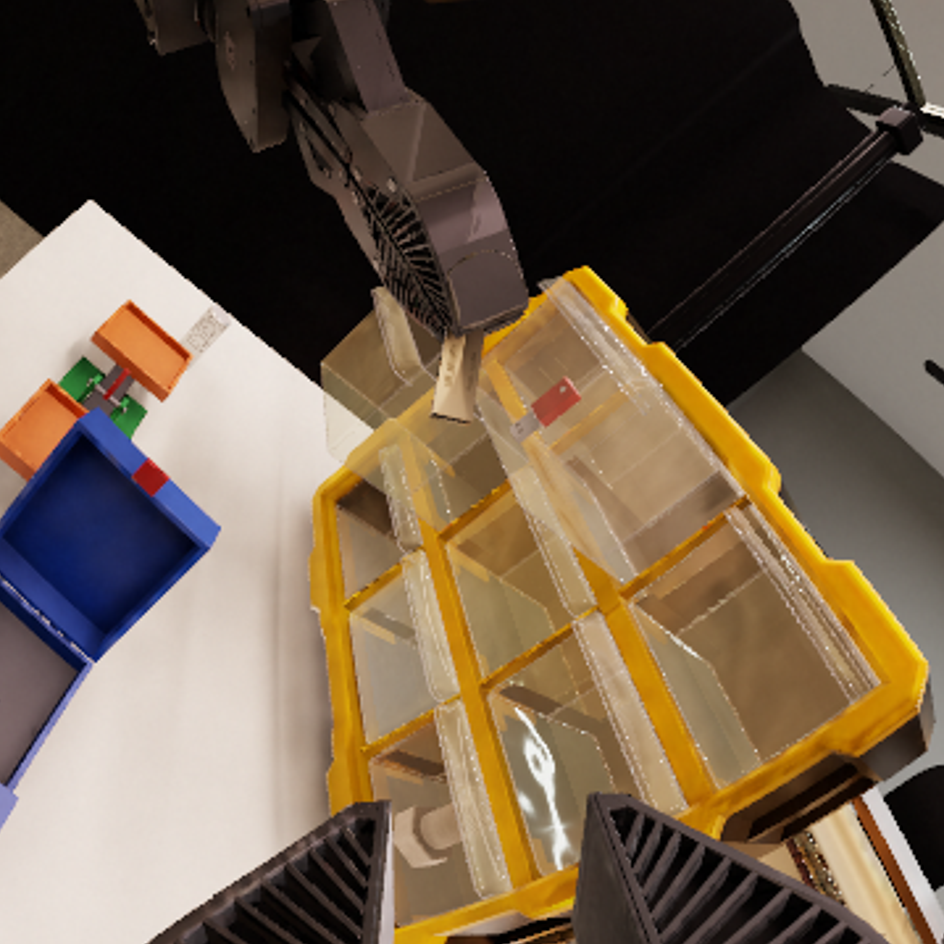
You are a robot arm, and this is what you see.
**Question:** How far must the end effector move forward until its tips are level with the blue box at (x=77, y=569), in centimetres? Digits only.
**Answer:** 19.6

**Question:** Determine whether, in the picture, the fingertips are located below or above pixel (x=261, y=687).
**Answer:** below

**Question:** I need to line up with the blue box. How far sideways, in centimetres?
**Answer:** 17.8 to the left

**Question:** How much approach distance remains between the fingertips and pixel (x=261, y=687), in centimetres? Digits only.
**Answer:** 29.7

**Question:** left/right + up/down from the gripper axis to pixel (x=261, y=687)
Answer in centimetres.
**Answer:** 11.9 to the left / 13.8 down

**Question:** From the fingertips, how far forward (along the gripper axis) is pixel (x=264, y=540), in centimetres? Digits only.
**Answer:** 41.5

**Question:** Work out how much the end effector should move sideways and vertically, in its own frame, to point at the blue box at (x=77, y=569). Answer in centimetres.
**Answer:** 17.8 to the left / 2.9 down

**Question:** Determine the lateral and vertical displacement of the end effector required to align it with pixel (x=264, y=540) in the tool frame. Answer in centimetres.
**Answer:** 14.1 to the left / 7.3 down

